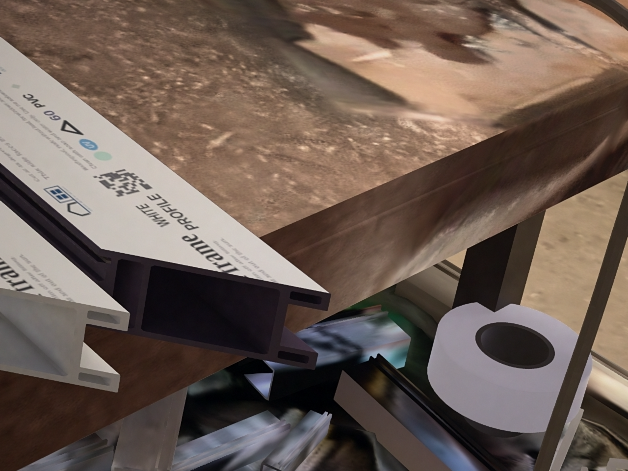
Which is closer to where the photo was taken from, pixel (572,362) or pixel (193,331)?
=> pixel (193,331)
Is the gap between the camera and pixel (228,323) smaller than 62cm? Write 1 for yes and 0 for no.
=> 0
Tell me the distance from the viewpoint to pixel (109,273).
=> 84.0cm
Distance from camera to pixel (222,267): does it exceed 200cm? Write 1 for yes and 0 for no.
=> 0
